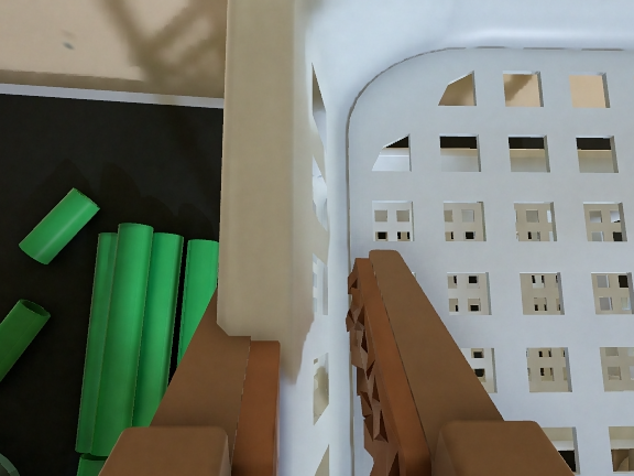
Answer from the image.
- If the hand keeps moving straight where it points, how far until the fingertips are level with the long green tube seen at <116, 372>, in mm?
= 256
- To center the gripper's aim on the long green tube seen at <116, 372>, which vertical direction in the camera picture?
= down
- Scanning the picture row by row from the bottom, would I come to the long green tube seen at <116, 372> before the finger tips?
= yes
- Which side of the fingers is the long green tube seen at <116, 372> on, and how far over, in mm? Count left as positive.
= 162
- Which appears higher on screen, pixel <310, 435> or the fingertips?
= the fingertips
